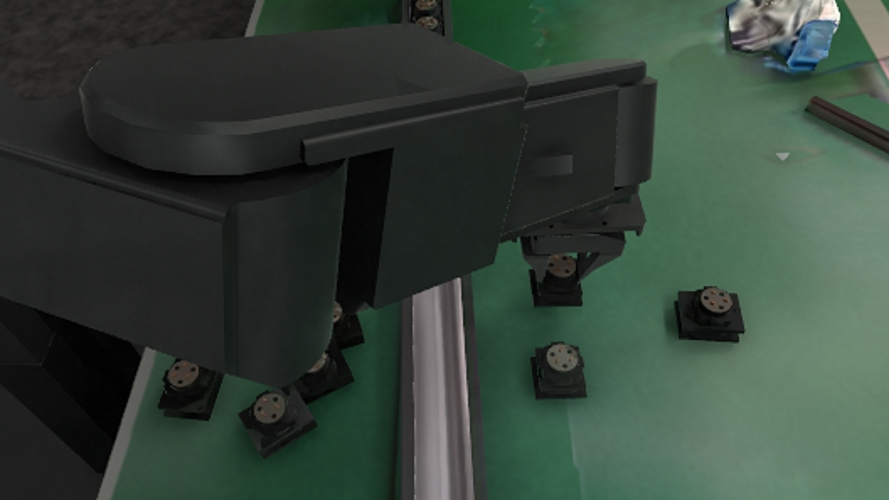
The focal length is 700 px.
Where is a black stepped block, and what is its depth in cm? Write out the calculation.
Position in the image: (548, 372)
Endpoints: (555, 341), (560, 398)
Apparent size = √((560 - 555)² + (398 - 341)²) = 57 px
Real size ≈ 5.1 cm
Distance = focal length · real size / apparent size = 700 · 5.1 / 57 = 62.6 cm
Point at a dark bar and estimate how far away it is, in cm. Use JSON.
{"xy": [844, 122], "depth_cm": 77.5}
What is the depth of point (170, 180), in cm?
21.8
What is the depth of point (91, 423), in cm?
98.5
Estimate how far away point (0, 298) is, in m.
0.784
